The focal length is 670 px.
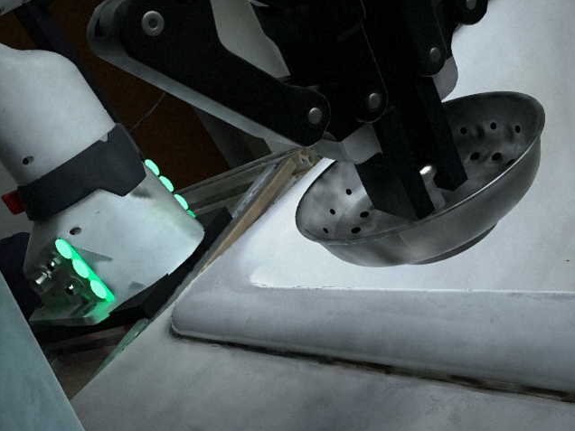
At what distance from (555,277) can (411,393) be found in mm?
377

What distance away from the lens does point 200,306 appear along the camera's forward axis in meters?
0.42

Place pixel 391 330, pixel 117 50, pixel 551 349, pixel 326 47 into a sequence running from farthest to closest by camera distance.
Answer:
pixel 391 330
pixel 551 349
pixel 326 47
pixel 117 50

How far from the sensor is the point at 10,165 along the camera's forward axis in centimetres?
61.9

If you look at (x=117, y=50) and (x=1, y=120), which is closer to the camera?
(x=117, y=50)

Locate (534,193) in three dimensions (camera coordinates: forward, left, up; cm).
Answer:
(66.4, -24.5, 2.1)

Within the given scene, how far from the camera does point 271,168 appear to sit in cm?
82.5

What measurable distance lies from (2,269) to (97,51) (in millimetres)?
858

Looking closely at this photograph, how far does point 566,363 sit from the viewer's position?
0.742 feet

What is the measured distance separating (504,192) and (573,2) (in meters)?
0.63

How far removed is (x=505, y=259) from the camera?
0.62 m

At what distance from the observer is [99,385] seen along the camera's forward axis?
441 millimetres

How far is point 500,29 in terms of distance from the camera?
66.7 cm

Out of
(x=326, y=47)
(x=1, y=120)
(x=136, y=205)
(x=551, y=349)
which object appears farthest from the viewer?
(x=136, y=205)

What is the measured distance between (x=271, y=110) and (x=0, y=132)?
1.651 feet

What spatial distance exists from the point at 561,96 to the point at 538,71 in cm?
4.4

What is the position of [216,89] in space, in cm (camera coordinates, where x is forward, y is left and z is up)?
(15.4, 1.6, 2.9)

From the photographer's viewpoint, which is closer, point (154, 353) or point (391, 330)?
point (391, 330)

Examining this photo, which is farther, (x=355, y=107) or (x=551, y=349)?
(x=551, y=349)

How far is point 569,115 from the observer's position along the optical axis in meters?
0.72

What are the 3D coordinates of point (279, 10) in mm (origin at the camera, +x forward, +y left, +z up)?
(183, 2, 56)

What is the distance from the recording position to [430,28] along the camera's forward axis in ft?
0.60

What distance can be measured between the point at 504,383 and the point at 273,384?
4.89 inches
